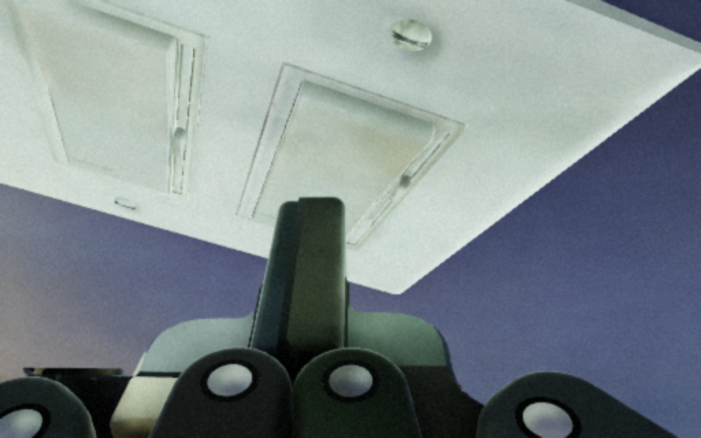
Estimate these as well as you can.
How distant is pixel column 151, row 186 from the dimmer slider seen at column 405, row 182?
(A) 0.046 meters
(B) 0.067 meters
(B)
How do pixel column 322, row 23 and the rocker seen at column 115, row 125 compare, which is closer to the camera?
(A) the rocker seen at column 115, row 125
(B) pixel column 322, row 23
(B)
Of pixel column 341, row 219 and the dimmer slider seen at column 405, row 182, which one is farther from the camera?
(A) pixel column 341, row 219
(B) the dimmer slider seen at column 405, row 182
(B)
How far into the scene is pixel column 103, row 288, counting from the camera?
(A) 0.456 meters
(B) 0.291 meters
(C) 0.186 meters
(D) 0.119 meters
(B)
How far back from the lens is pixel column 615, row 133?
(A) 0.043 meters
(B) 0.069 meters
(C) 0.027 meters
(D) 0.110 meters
(D)
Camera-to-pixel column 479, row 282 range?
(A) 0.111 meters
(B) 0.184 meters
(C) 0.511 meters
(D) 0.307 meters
(B)
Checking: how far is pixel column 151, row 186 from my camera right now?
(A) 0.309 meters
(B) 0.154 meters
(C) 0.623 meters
(B)
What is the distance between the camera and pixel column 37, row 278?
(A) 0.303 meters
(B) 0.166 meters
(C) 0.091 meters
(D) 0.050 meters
(A)
